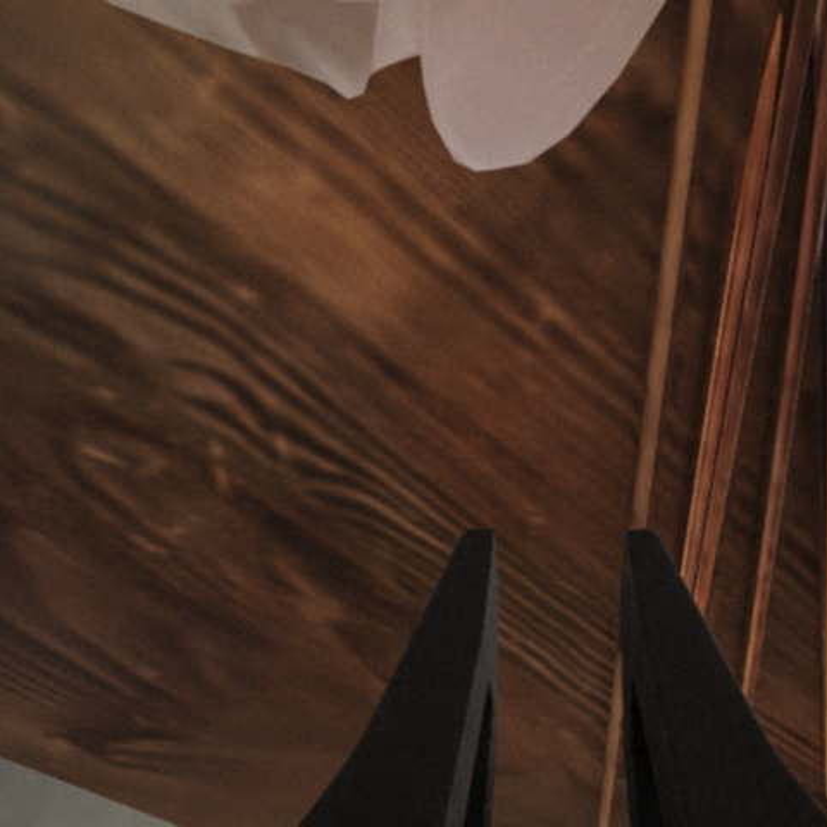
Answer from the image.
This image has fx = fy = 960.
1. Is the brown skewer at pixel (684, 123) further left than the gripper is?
no
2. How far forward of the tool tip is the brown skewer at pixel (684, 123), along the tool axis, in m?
0.05 meters
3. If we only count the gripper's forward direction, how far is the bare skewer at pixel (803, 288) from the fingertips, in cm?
4 centimeters
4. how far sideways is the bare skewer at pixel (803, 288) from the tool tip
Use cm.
right by 3 centimeters
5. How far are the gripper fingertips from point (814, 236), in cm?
6 centimeters
